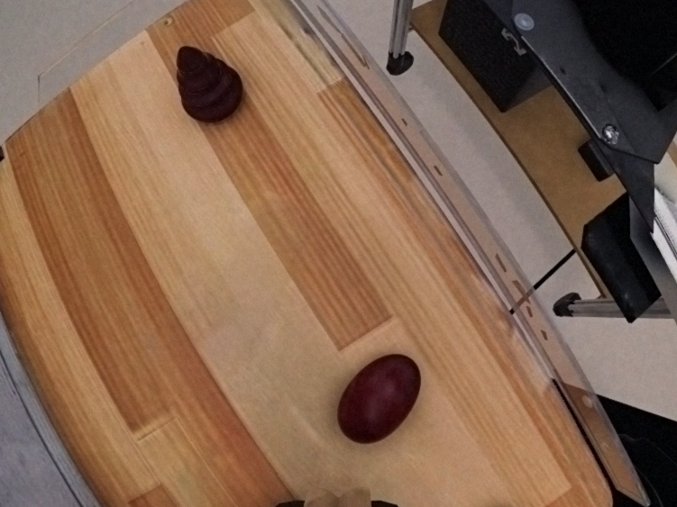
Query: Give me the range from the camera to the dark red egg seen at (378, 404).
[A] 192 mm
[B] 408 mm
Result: [A]
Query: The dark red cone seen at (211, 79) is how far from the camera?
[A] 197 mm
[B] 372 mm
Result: [A]
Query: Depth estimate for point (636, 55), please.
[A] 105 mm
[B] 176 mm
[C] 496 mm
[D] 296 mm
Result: [B]
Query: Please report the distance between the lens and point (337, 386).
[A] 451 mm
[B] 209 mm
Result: [B]
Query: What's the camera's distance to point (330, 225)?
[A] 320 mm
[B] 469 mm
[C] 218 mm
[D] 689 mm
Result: [C]
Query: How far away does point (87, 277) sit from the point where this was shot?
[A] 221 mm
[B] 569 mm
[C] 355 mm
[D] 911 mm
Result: [A]
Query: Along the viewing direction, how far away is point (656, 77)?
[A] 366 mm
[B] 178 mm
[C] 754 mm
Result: [B]
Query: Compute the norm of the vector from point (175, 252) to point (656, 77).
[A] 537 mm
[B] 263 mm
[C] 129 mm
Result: [B]
